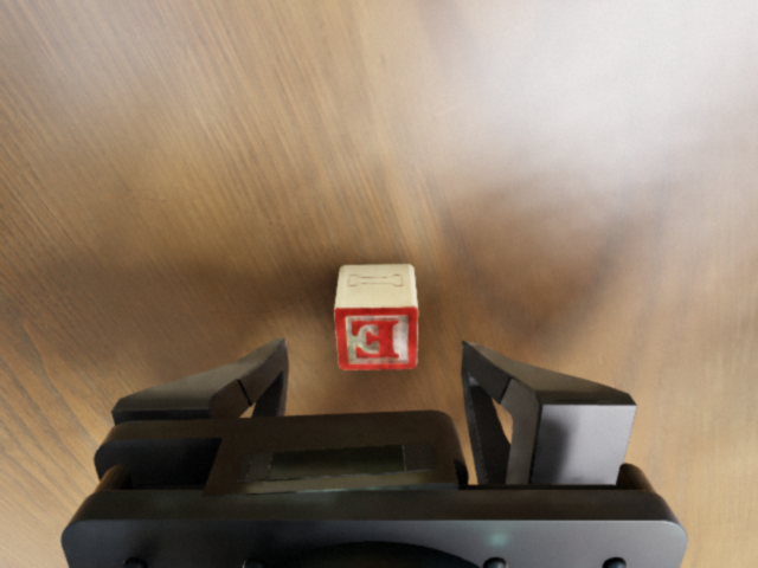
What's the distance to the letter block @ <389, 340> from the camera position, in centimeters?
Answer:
18.9 cm
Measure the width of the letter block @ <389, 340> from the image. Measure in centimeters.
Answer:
3.0 cm
